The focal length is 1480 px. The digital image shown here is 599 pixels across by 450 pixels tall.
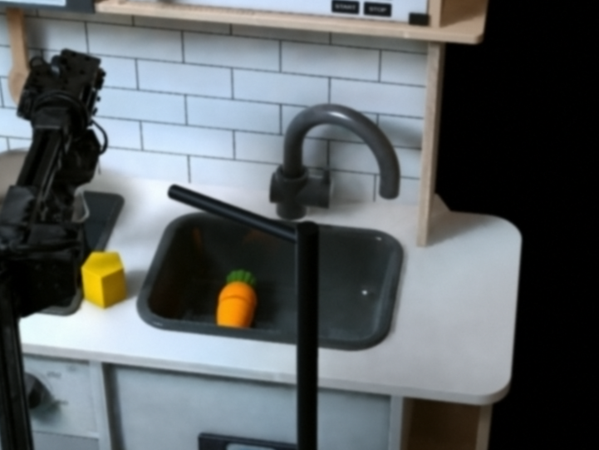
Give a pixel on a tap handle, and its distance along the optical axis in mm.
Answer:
(328, 185), 1501 mm

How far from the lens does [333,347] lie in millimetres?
1364

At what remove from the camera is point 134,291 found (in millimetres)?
1432

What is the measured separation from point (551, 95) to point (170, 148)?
0.970 m

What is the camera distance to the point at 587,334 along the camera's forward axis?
2.211 m

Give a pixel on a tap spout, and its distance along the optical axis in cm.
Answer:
[383,156], 142.2 cm

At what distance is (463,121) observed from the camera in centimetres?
241.9

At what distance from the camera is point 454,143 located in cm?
245.1

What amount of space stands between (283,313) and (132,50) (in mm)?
306

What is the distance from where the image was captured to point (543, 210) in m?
2.458

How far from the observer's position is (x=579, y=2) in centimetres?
220.4

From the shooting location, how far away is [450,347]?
1.368 metres

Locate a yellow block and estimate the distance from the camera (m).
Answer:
[96,284], 1.396 m

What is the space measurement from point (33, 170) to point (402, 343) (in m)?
0.410

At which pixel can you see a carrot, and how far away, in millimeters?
(232, 310), 1451 millimeters

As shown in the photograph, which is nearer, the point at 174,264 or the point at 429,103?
the point at 429,103

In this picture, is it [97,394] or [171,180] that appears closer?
[97,394]

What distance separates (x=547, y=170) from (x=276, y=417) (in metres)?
1.146

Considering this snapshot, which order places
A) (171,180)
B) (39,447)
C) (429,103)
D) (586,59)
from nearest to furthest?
(429,103)
(39,447)
(171,180)
(586,59)

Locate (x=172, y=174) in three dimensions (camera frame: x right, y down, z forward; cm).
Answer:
(-13.5, -5.4, 157.1)

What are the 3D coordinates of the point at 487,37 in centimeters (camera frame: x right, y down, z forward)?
(29.1, -28.9, 228.4)
